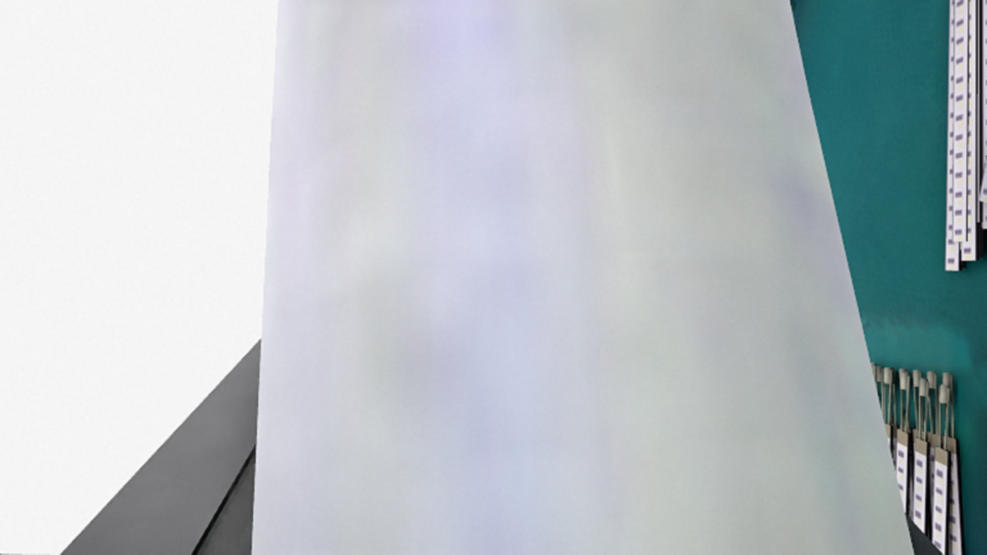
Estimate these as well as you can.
**Tell me which way, left or right, the TCP should go for the white strip near (905, 477).**
right

**how about the white strip near (905, 477), up or down from the gripper axis in the gripper cam?**
down

**What depth does the camera see the white strip near (905, 477) at? Report lengths in inches. No need to be exact.**
roughly 15 inches

